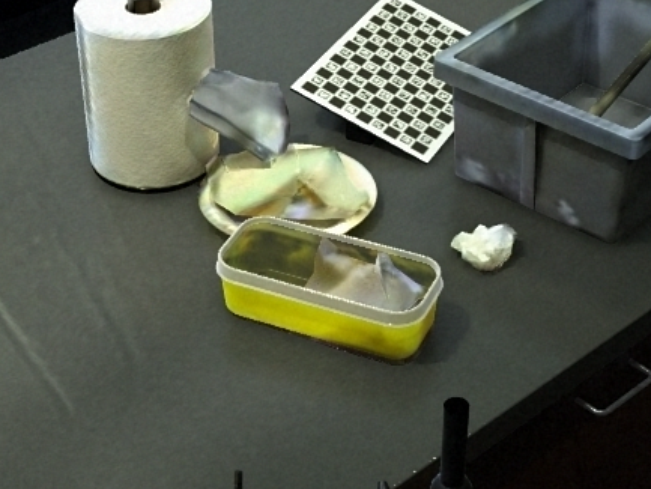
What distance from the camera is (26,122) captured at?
6.313 feet

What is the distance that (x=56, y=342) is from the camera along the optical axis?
1.57 meters

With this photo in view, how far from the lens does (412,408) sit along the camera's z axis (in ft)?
4.87

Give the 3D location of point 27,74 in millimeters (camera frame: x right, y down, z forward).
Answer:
(-403, -230, 2023)

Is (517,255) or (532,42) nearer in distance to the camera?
(517,255)

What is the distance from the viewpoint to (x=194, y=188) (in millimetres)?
1800

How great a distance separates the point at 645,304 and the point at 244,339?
43.9 centimetres

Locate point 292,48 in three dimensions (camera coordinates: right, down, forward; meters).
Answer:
(-0.046, -0.274, 2.077)

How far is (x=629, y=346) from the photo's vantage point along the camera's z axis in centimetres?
161.0

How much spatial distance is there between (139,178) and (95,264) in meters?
0.14

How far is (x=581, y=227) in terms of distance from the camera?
1714 mm

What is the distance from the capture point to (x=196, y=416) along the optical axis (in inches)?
58.20

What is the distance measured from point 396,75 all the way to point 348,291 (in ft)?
1.64

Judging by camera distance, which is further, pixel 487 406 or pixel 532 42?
pixel 532 42

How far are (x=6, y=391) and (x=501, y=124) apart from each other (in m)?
0.63

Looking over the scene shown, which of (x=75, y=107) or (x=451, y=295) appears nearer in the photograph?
(x=451, y=295)

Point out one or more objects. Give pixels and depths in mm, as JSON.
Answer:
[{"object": "crumpled tissue", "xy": [490, 247], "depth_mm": 1659}, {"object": "calibration board", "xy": [379, 101], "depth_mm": 1896}, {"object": "yellow box", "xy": [271, 306], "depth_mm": 1566}, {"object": "paper towel roll", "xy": [169, 78], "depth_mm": 1700}]

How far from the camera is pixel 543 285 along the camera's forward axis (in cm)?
164.2
